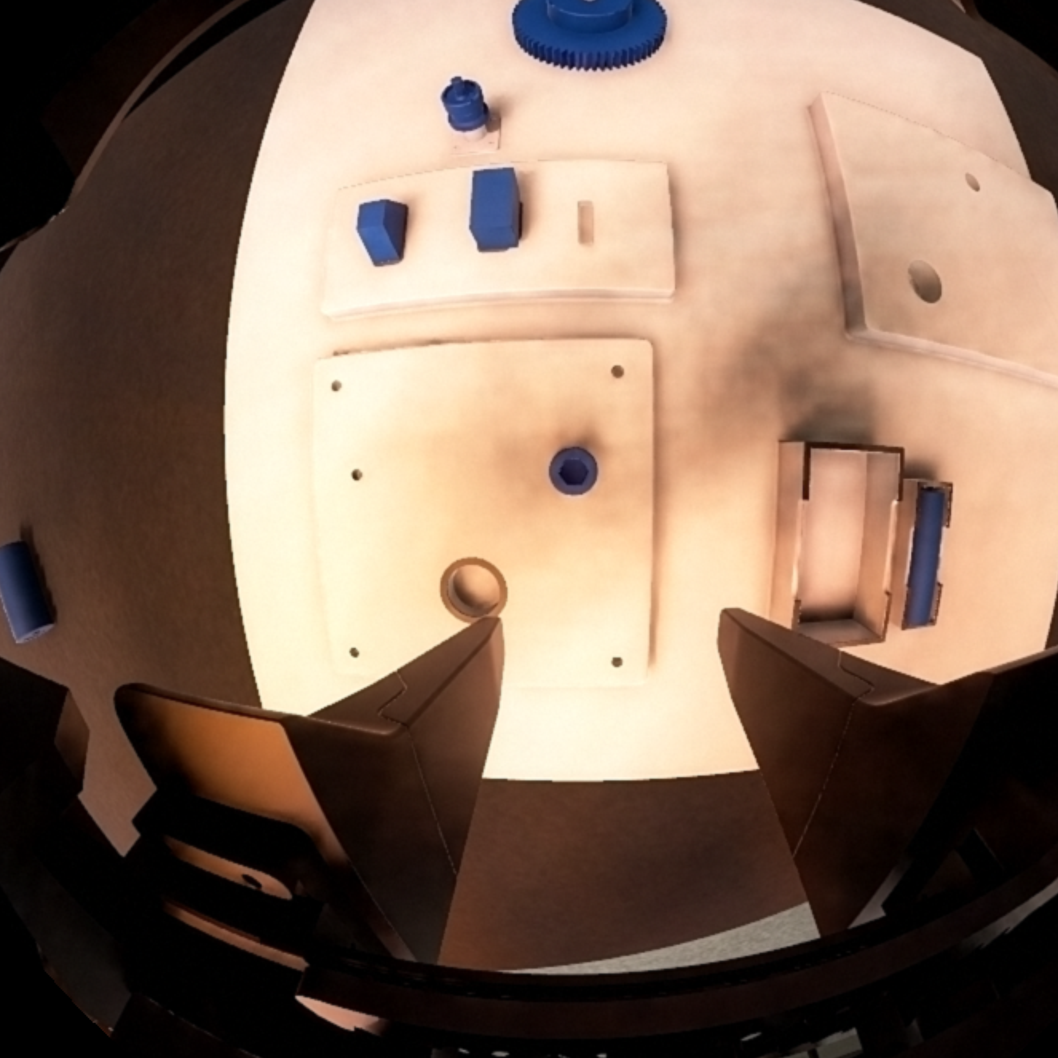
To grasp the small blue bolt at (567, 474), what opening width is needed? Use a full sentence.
In reality, the small blue bolt at (567, 474) is 0.5 in wide.
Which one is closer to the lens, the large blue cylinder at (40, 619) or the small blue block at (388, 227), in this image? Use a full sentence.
In the depth comparison of the large blue cylinder at (40, 619) and the small blue block at (388, 227), the closer one is the small blue block.
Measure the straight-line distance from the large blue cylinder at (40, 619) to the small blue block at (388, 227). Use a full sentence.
Measured point to point, the large blue cylinder at (40, 619) and the small blue block at (388, 227) are 12.4 in apart.
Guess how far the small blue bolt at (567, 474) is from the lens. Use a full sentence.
The image puts the small blue bolt at (567, 474) at a depth of 5.0 in.
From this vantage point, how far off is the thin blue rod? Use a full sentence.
From the viewpoint of this photo, the thin blue rod is 5.5 in away.
